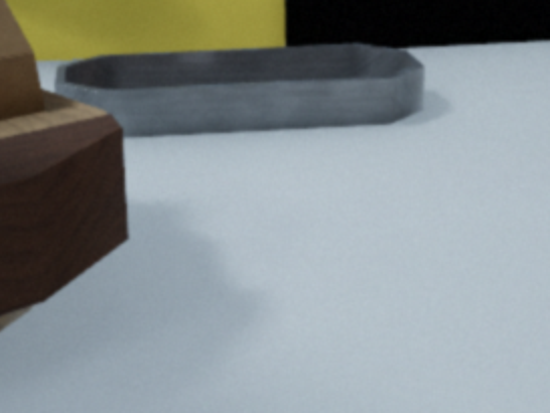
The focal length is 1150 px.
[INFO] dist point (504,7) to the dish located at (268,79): 5.7 in
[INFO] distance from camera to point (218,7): 21.2 in
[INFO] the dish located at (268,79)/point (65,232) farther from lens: the dish located at (268,79)
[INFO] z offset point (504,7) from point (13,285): 12.7 in
